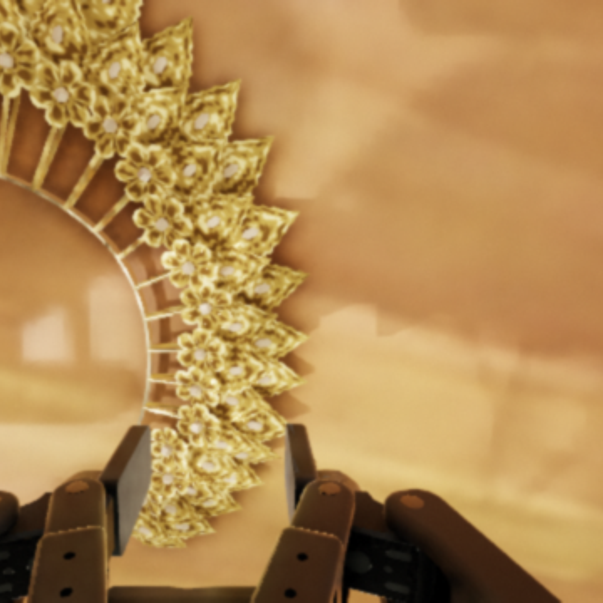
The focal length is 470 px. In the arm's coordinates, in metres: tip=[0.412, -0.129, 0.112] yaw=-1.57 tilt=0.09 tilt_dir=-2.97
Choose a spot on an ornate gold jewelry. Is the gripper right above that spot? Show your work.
Ornate gold jewelry: at (166, 164)
Where the gripper would land: (226, 377)
Offset right in the picture ≈ -0.024 m
Offset up in the picture ≈ 0.096 m
Picture right, in the arm's axes = (cos(yaw), sin(yaw)) = (cos(-1.57), sin(-1.57)) = (0.001, -1.000)
Picture up, in the arm's axes = (-sin(yaw), cos(yaw)) = (1.000, 0.001)
Move = offset right · picture right + offset up · picture up = -0.024 · (0.001, -1.000) + 0.096 · (1.000, 0.001) = (0.096, 0.024) m
New position = tip + move = (0.412, -0.129) + (0.096, 0.024) = (0.508, -0.105) m
Distance to move = √(0.096² + 0.024²) = 0.099 m
Lined up (within 0.02 m)? 0.099 ≥ 0.02, so no
